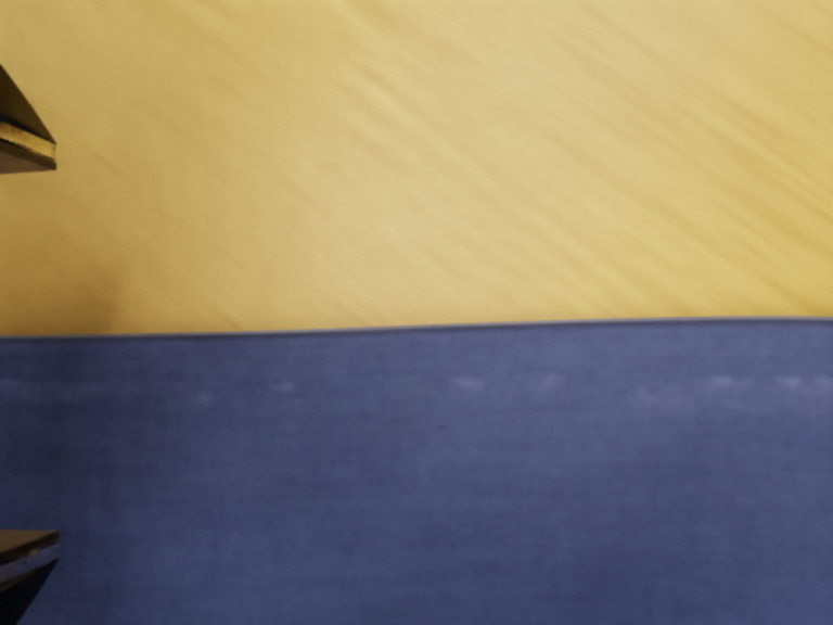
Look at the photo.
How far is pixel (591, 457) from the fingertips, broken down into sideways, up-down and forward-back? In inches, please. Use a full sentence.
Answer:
My fingers reach pixel (591, 457) once I move 4 inches right, 1 inch down and 1 inch forward.
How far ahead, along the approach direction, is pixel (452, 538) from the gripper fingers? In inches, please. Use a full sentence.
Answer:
The forward offset of pixel (452, 538) from the gripper's fingertips along the tool axis is 1 inch.
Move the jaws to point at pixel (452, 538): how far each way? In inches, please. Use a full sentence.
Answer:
For a straight-on approach to pixel (452, 538), shift the end effector 3 inches right and 1 inch down.
